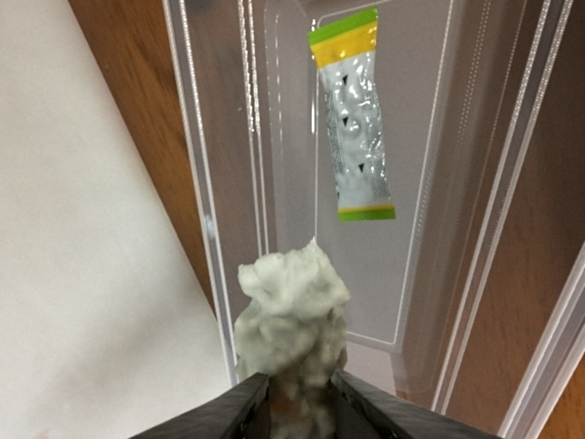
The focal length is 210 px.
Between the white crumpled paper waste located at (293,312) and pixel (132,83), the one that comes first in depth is the white crumpled paper waste located at (293,312).
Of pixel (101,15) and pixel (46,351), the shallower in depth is pixel (46,351).
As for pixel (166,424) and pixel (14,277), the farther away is pixel (14,277).
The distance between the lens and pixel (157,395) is 22.1 centimetres.
